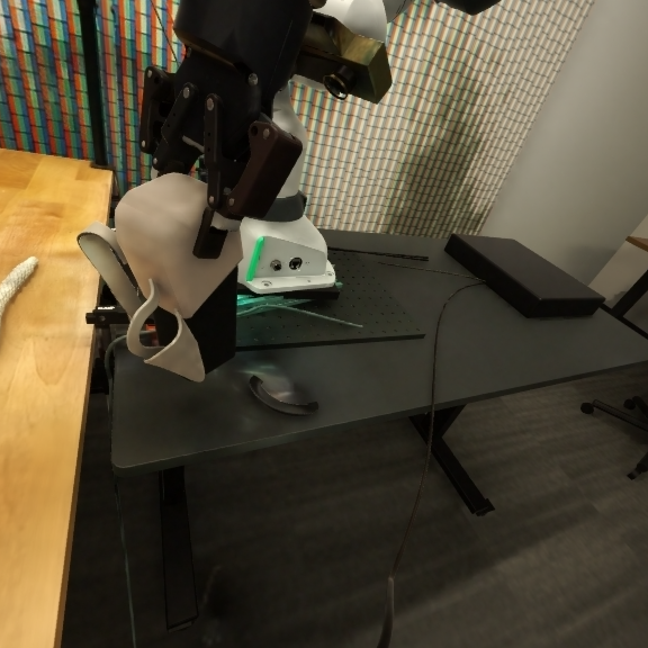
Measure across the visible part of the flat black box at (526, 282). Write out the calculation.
Real size ≈ 38.3 cm
Edges: (451, 234), (579, 316)
Size in the image = √((579 − 451)² + (316 − 234)²) = 152 px
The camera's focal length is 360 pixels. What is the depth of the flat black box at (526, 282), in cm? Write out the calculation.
Distance from the camera = focal length × real size / size in the image = 360 × 38.3 / 152 = 90.7 cm
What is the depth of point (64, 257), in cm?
60.0
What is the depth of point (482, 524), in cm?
123.4
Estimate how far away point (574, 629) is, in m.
1.051
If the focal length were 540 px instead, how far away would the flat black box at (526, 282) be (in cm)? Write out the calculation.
Distance from the camera = focal length × real size / size in the image = 540 × 38.3 / 152 = 136.1 cm
